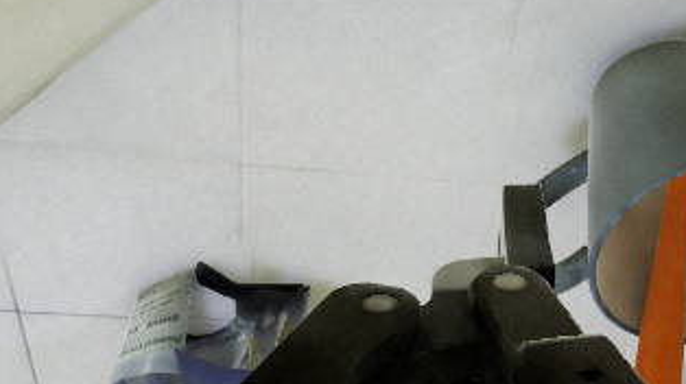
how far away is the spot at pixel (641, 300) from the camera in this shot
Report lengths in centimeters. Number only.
34.0

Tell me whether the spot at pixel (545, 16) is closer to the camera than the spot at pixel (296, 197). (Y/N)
Y

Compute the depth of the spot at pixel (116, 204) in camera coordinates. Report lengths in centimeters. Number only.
42.9

